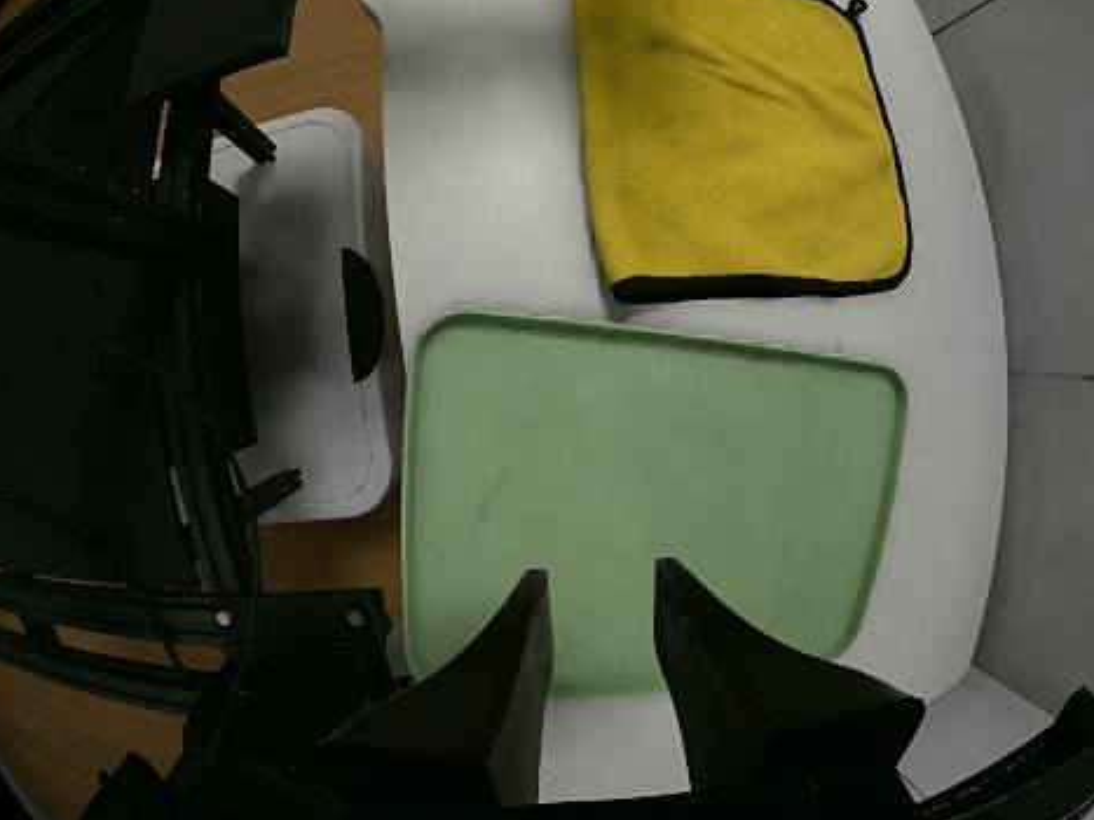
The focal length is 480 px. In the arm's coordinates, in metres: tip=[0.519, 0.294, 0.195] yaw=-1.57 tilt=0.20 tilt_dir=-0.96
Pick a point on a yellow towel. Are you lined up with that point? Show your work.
Yellow towel: pixel (682, 186)
Going straight down, the gripper lands at: (540, 452)
Offset right in the image ~ 0.099 m
Offset up in the image ~ 0.162 m
Image right, in the arm's axes = (cos(yaw), sin(yaw)) = (cos(-1.57), sin(-1.57)) = (0.001, -1.000)
Image up, in the arm's axes = (-sin(yaw), cos(yaw)) = (1.000, 0.001)
Move = offset right * image right + offset up * image up = 0.099 * (0.001, -1.000) + 0.162 * (1.000, 0.001) = (0.162, -0.099) m
Target = tip + move = (0.519, 0.294) + (0.162, -0.099) = (0.681, 0.195) m
Distance to move = sqrt(0.162**2 + (-0.099)**2) = 0.190 m
Lined up (within 0.02 m)? 0.190 >= 0.02, so no
